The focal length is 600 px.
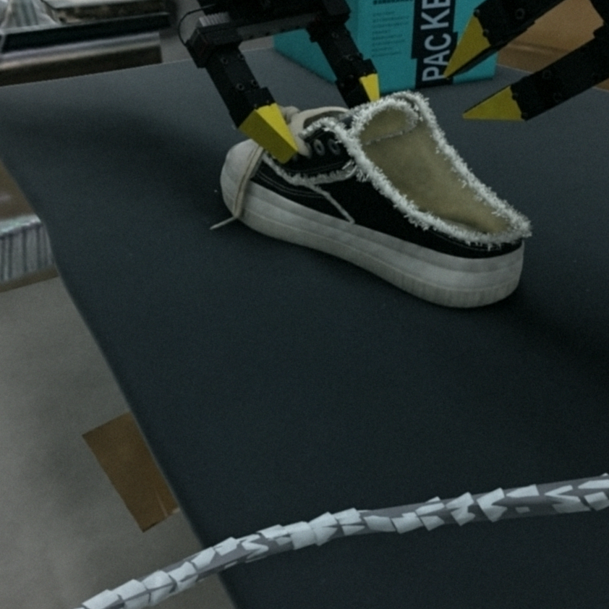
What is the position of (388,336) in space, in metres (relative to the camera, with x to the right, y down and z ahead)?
(0.050, 0.019, 0.359)

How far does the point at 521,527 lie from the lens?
0.814ft

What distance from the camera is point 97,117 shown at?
75.4 centimetres

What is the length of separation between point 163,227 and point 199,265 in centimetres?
7.5

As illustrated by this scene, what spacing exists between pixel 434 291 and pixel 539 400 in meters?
0.099

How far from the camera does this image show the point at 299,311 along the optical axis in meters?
0.384

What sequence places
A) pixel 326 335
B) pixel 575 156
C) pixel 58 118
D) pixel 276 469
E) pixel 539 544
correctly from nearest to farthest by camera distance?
pixel 539 544 → pixel 276 469 → pixel 326 335 → pixel 575 156 → pixel 58 118

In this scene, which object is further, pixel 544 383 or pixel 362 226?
pixel 362 226

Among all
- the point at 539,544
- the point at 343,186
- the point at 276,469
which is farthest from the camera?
the point at 343,186

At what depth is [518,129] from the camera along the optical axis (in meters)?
0.661

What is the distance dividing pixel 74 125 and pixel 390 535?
656 mm

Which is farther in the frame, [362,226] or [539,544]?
[362,226]

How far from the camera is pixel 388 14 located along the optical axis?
73.6cm

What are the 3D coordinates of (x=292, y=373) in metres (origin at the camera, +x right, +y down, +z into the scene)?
(-0.007, 0.039, 0.335)

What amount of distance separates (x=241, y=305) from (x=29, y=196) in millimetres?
300

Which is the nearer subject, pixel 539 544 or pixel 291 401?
pixel 539 544

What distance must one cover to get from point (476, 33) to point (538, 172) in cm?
28.3

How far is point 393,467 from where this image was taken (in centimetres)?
27.7

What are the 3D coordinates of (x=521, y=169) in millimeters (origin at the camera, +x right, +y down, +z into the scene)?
(207, -129, 565)

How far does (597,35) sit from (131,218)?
37.5 cm

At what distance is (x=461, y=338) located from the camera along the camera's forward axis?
1.162 ft

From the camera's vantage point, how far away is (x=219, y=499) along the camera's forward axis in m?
0.267

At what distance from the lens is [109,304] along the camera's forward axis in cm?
40.0
